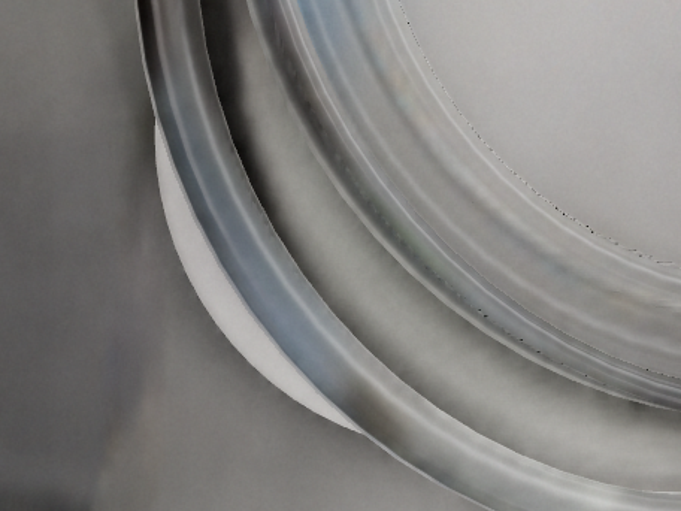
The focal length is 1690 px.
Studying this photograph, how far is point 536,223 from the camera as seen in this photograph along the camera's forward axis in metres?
0.124

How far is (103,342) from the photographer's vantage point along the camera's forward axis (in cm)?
19.3

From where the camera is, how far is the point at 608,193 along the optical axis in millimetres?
128

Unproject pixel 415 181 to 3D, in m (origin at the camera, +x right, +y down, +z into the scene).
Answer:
(0.006, -0.005, 0.123)

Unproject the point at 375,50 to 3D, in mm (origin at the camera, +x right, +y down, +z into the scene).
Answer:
(3, -15, 122)

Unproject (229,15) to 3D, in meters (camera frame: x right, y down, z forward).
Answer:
(-0.009, -0.019, 0.132)

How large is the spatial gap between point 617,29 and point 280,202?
0.029 m

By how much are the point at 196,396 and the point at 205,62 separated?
0.080m

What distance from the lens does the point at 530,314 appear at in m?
0.120

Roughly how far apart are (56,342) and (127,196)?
1.9 cm

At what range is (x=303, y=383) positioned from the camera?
0.167 meters

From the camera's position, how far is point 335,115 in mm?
116

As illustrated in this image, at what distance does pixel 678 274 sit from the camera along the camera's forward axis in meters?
0.126

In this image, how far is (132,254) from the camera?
19.5cm

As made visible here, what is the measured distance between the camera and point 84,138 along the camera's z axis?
0.635 feet
